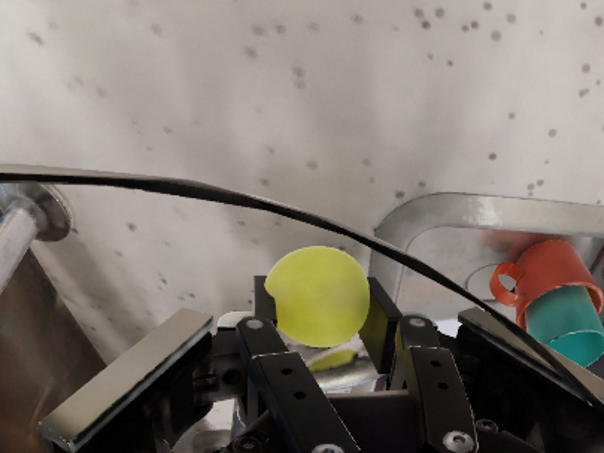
Would the hand remain short of the orange red cup seen at column 530, row 280 following a 4.3 inches forward move along its axis? Reply YES or NO. -> NO
Operator check: the orange red cup seen at column 530, row 280 left or right of TCP? Reply in plain English. -> right
